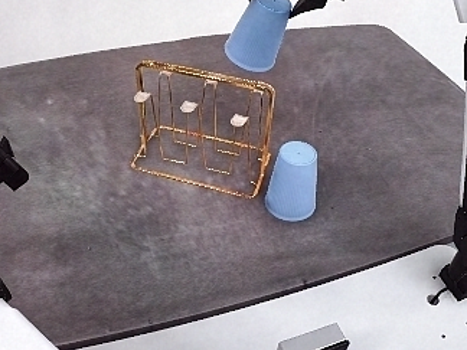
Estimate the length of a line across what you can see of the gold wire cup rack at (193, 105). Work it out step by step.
Physical size ≈ 21.7 cm
Edges: (140, 117), (267, 142)
Size in the image = √((267 − 140)² + (142 − 117)²) = 129 px
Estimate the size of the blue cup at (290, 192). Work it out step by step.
Physical size ≈ 12.7 cm
Edges: (289, 221), (293, 141)
Size in the image = √((293 − 289)² + (221 − 141)²) = 80 px
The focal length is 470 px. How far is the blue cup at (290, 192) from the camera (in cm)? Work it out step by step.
Distance from the camera = focal length × physical size / size in the image = 470 × 12.7 / 80 = 74.6 cm
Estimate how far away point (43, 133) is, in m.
0.835
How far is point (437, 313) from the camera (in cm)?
62.8
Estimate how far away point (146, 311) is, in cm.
58.3
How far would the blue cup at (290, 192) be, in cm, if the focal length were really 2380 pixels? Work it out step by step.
Distance from the camera = focal length × physical size / size in the image = 2380 × 12.7 / 80 = 377.8 cm
